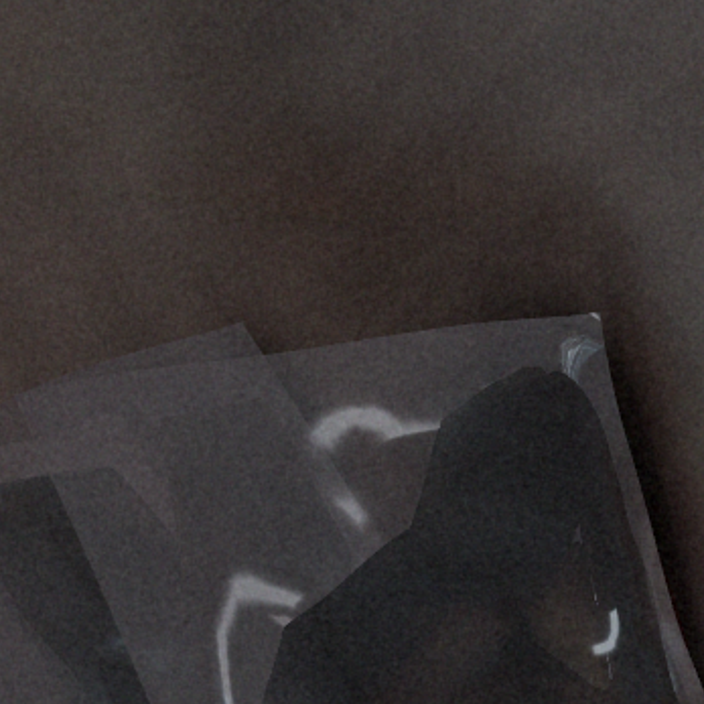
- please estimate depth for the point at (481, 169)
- 0.164 m.
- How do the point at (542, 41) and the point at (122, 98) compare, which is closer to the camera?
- The point at (542, 41).
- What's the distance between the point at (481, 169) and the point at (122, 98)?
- 0.087 m.
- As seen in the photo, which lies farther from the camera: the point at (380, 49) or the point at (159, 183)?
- The point at (159, 183).
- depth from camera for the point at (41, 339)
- 0.233 m.
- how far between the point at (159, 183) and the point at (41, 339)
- 0.059 m.
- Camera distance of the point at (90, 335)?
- 0.224 m.
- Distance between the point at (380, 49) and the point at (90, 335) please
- 0.105 m.
